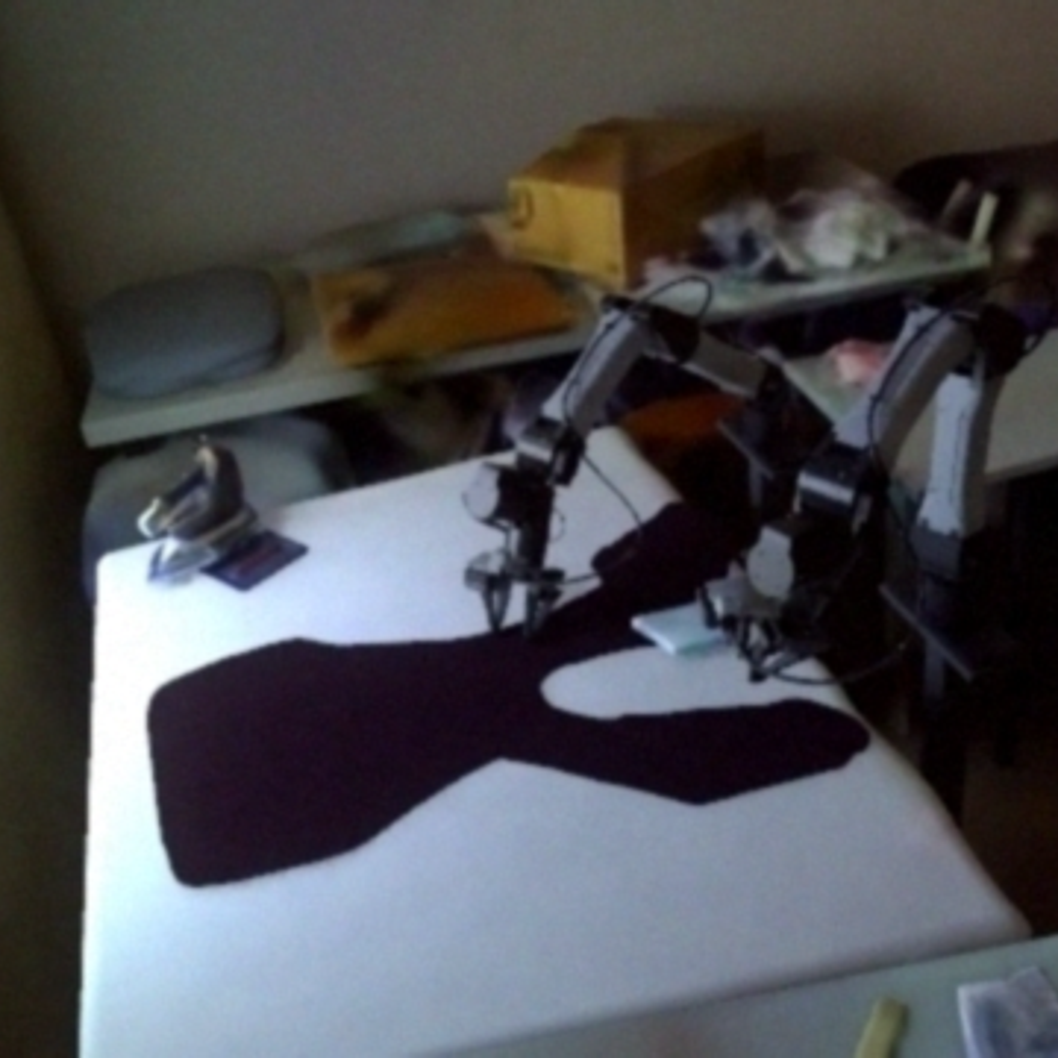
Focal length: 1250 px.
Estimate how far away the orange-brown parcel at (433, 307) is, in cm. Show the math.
True size ~ 49.1 cm
Endpoints: (320, 321), (554, 293)
Size in pixels = sqrt((554 - 320)**2 + (321 - 293)**2) = 236 px
Depth = focal length * true size / size in pixels = 1250 * 49.1 / 236 = 260.1 cm
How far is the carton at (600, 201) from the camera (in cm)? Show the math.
True size ~ 57.0 cm
Endpoints: (511, 207), (766, 192)
Size in pixels = sqrt((766 - 511)**2 + (207 - 192)**2) = 255 px
Depth = focal length * true size / size in pixels = 1250 * 57.0 / 255 = 279.4 cm
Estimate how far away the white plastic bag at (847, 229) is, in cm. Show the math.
True size ~ 32.1 cm
Endpoints: (756, 229), (910, 229)
Size in pixels = 910 - 756 = 154 px
Depth = focal length * true size / size in pixels = 1250 * 32.1 / 154 = 260.6 cm
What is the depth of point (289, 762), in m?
1.528
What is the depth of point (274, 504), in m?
2.440
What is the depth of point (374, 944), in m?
1.273
